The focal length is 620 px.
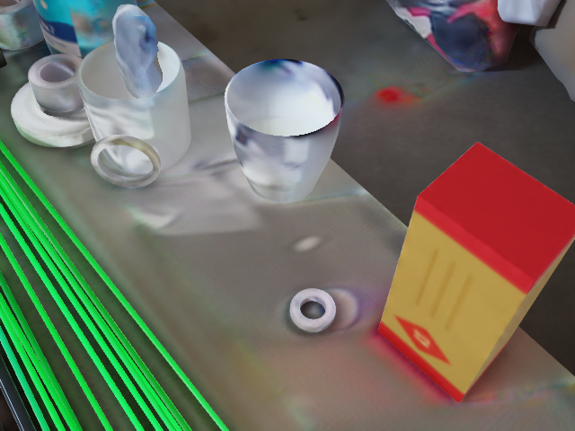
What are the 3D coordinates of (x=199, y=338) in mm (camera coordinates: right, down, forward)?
(-67, 95, 474)

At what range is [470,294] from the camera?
367 millimetres

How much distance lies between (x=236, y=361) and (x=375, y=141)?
1390 millimetres

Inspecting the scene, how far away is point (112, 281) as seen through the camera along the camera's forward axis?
504 mm

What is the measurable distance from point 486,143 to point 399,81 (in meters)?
0.351

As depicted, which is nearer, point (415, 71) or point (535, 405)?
point (535, 405)

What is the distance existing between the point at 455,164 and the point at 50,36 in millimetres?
455

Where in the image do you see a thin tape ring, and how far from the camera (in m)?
(151, 175), 0.554 m

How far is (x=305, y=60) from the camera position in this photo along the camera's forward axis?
2.010 m

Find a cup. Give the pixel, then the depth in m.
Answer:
(304,130), 0.577 m

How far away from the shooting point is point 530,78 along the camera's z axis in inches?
78.14

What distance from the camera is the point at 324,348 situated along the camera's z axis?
1.548 feet

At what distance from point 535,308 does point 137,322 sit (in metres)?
1.205

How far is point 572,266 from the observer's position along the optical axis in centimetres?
152.6

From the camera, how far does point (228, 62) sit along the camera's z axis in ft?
6.536

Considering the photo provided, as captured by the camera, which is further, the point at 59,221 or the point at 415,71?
the point at 415,71

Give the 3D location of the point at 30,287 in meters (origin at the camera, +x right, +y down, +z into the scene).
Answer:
(-0.201, 0.057, 0.484)

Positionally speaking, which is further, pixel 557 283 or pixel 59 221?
pixel 557 283

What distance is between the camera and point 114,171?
58.0 centimetres
